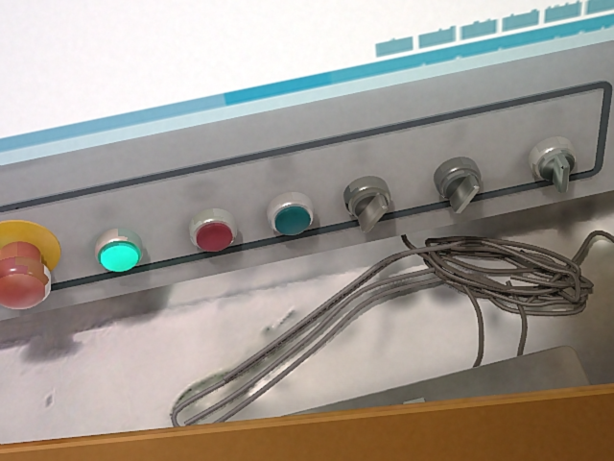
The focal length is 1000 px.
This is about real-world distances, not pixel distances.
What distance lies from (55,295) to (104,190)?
9.4 centimetres

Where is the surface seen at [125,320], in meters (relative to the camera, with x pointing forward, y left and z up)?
(0.686, 0.125, -0.062)

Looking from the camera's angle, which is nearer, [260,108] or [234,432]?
[234,432]

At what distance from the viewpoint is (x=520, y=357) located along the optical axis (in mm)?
624

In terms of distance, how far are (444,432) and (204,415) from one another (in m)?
0.390

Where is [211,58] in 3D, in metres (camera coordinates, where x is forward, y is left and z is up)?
(0.533, 0.051, 0.092)

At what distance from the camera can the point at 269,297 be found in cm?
68.8

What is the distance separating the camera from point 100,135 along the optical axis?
1.821 feet

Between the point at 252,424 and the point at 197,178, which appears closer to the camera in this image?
the point at 252,424

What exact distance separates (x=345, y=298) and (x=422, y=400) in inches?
4.20

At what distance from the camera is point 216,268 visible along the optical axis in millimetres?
646

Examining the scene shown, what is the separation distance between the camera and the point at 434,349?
0.654m

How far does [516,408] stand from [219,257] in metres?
0.398

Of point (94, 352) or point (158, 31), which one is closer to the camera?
point (158, 31)

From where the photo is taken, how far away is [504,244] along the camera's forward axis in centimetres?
68.1

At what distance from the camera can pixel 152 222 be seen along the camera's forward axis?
0.608 m

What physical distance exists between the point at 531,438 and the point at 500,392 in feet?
1.166

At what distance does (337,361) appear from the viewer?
65.4 cm

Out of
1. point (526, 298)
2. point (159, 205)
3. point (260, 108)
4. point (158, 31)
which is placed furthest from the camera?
point (526, 298)

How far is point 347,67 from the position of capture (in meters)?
0.553

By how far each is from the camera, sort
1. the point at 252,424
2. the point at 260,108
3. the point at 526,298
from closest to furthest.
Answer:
the point at 252,424 < the point at 260,108 < the point at 526,298

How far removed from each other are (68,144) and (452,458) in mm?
352

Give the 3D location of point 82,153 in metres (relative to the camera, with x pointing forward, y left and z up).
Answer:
(0.562, 0.126, 0.043)
